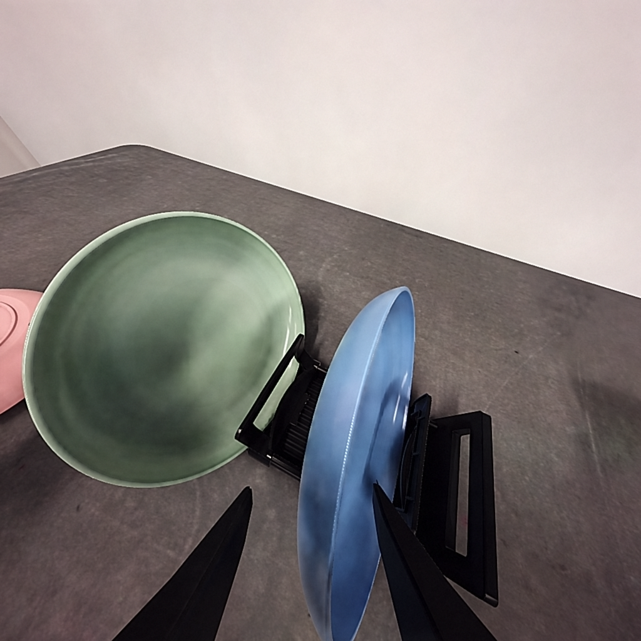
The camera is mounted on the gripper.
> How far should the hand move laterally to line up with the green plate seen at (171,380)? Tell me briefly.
Just about 4.2 inches to the left.
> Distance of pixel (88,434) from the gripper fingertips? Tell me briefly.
Looks like 5.0 inches.
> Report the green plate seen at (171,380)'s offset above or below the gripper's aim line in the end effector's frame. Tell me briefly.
Target offset 1.0 inches up.
